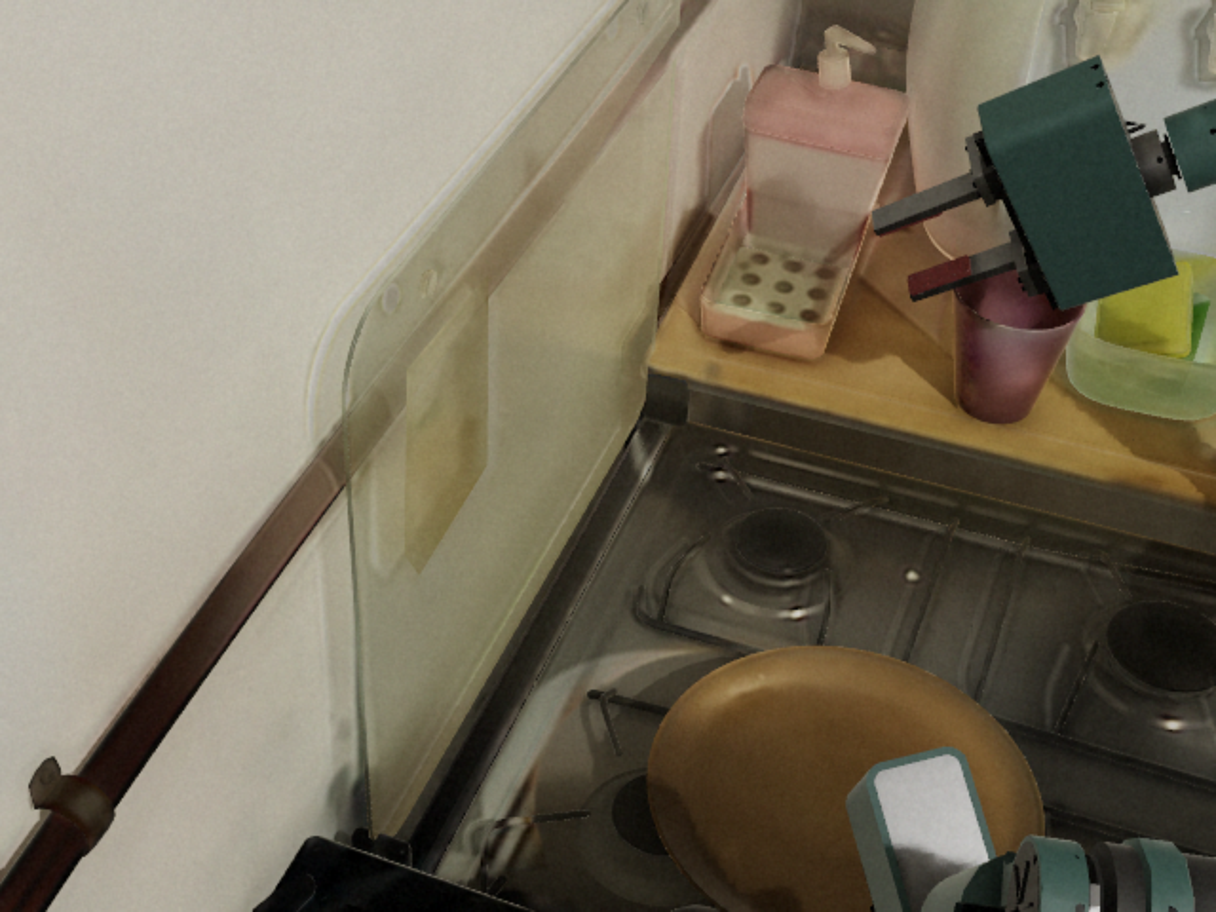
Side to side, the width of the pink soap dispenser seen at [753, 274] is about 4.3 inches.
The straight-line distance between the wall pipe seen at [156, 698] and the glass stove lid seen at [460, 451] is 11.3 inches.
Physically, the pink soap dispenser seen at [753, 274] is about 6.6 inches in length.
